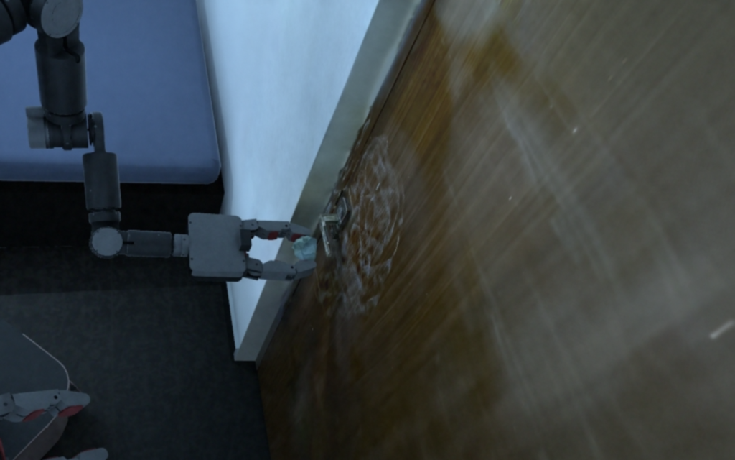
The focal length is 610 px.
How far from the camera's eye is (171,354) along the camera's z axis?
83.42 inches

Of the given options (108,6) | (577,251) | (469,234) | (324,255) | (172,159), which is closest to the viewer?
(577,251)

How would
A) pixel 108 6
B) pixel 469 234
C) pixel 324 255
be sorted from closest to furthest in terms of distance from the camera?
1. pixel 469 234
2. pixel 324 255
3. pixel 108 6

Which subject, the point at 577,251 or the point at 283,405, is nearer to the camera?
the point at 577,251

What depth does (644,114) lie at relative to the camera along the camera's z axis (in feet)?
2.042

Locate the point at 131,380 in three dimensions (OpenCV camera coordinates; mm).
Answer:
(-787, 502, 2025)

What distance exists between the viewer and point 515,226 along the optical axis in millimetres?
819

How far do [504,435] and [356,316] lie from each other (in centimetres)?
53.9

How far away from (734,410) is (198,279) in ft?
3.188

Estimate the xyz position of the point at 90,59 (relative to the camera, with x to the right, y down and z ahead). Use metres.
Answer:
(-0.994, -0.611, 2.174)

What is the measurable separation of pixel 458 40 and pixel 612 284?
18.39 inches

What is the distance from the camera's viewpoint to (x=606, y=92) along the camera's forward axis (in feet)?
2.193

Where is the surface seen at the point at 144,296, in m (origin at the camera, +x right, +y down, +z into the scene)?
(-0.811, 0.242, 2.209)

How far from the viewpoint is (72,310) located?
6.869ft

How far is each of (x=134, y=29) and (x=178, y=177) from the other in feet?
2.272

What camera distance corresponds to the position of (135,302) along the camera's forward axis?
2185 millimetres

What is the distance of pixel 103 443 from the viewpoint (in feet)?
6.197

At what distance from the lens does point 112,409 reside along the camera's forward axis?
195.4 cm

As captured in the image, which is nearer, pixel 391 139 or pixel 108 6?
pixel 391 139

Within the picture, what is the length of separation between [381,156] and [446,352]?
419 millimetres

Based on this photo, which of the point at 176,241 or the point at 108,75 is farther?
the point at 108,75

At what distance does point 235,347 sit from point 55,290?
65.8 centimetres

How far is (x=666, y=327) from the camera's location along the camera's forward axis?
0.602 metres
